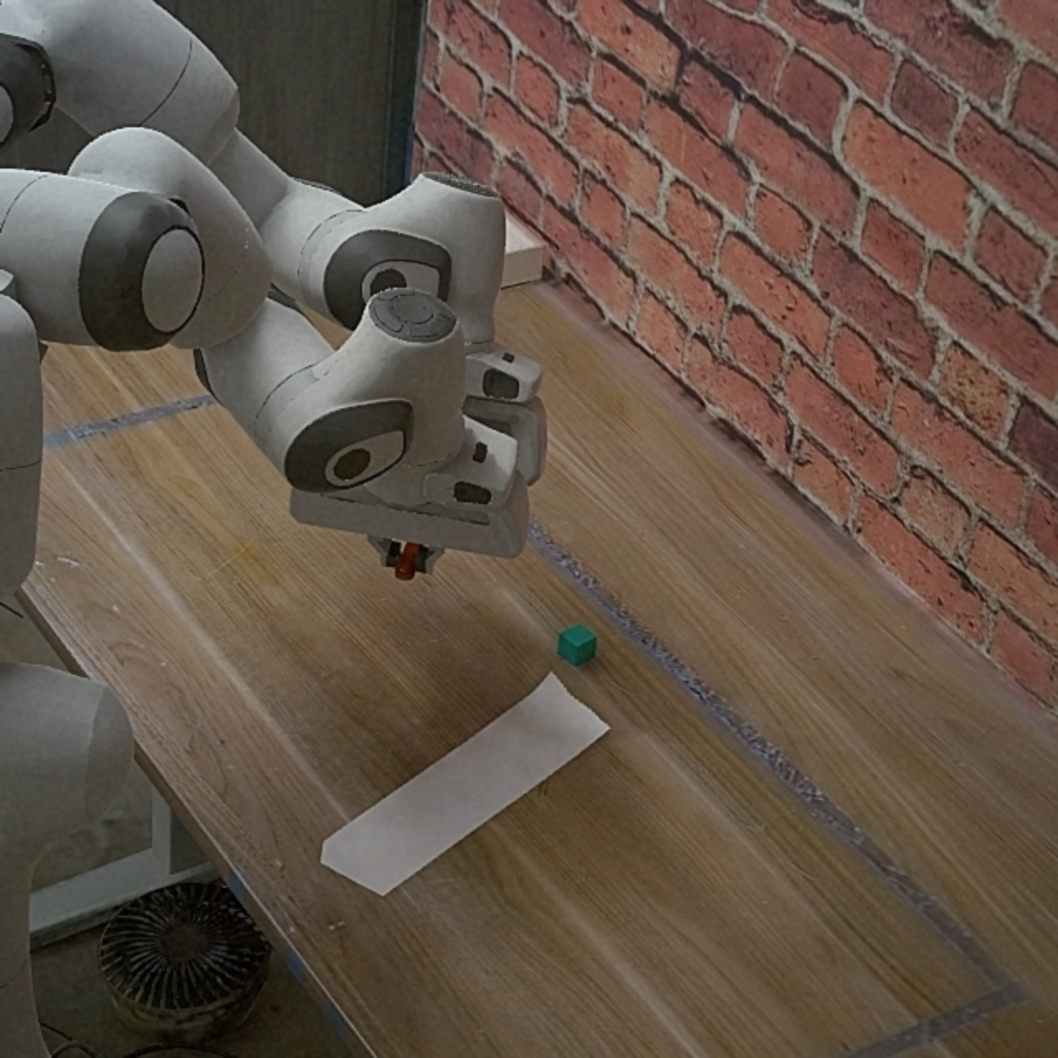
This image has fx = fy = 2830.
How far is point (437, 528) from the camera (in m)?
2.35
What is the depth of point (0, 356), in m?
1.78
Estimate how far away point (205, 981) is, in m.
3.29
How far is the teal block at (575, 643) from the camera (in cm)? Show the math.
Physical span ≈ 3.9 cm
Edges: (560, 632), (593, 657)
Span in the image = √((593 − 560)² + (657 − 632)²) = 41 px
Distance from the camera = focal length × physical span / span in the image = 2830 × 3.9 / 41 = 269.2 cm
